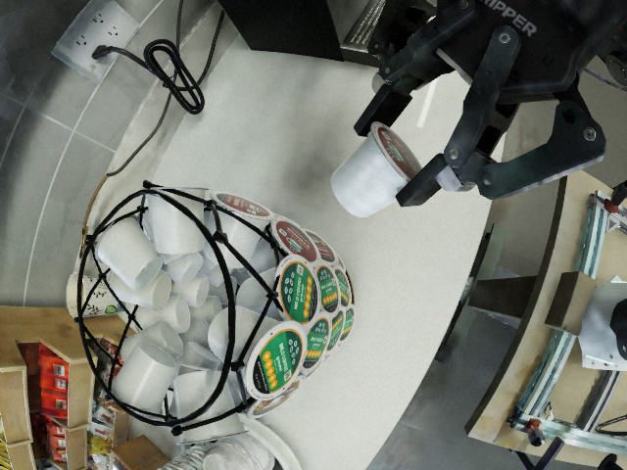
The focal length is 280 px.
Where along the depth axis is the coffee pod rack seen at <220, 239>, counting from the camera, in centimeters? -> I'd estimate 13.2cm.
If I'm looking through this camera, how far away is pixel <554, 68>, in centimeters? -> Estimated at 6.4cm.
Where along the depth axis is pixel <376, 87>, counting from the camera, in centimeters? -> Somewhere near 14.7cm.
